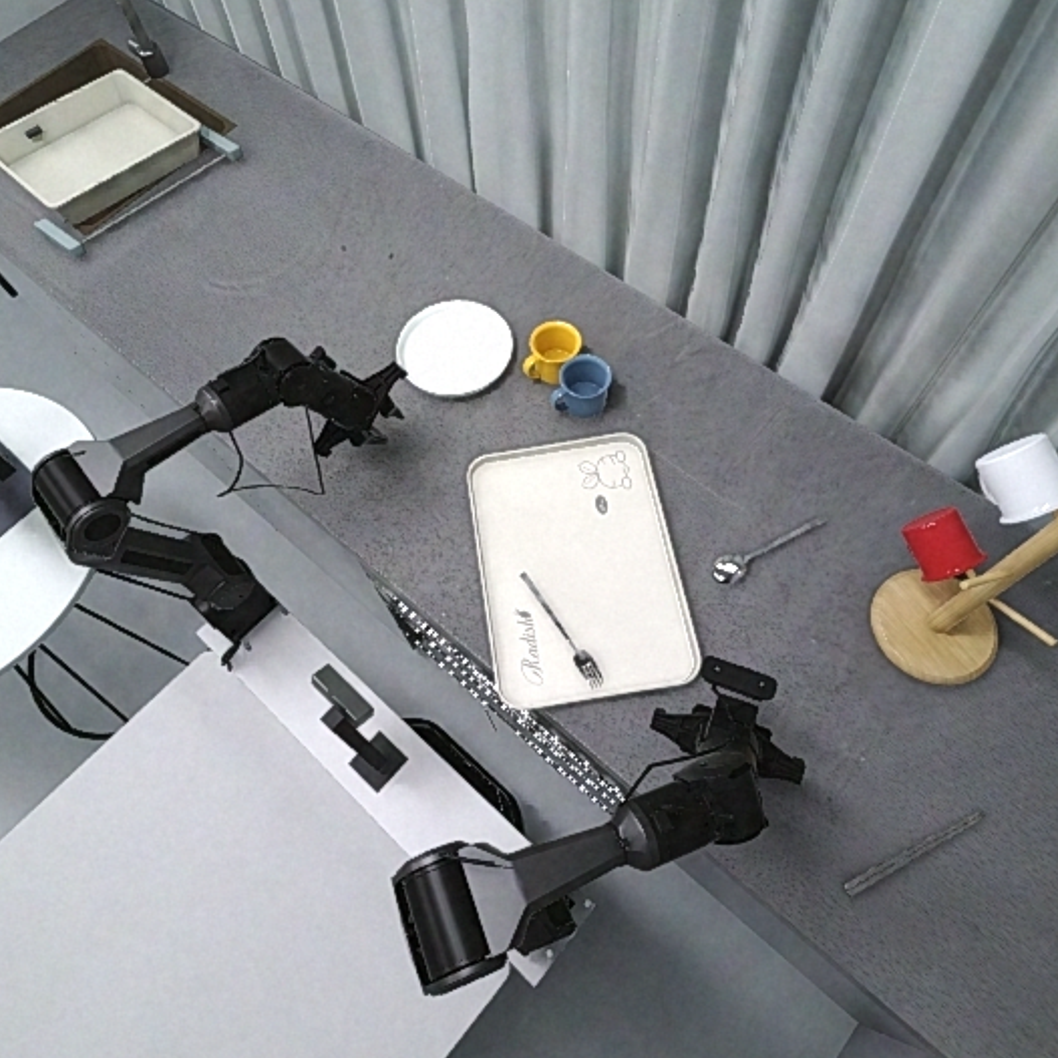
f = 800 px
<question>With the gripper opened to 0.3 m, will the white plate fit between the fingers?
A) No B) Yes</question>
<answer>B</answer>
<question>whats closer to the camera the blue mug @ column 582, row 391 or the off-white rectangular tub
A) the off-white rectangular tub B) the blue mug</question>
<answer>B</answer>
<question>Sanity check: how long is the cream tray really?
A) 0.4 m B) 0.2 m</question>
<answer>A</answer>
